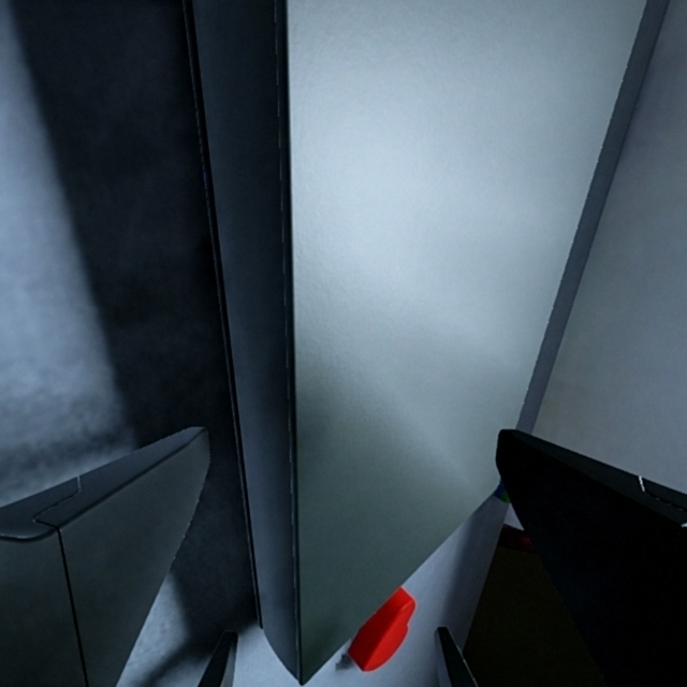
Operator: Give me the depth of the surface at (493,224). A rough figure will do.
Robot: The depth is 13 cm.
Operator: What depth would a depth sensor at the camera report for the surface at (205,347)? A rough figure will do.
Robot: Close to 12 cm.
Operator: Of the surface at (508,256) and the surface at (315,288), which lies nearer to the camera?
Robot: It's the surface at (315,288).
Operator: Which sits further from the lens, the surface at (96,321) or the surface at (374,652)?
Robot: That would be the surface at (374,652).
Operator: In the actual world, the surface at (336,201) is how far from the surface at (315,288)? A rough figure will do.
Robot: That's roughly 2 cm.
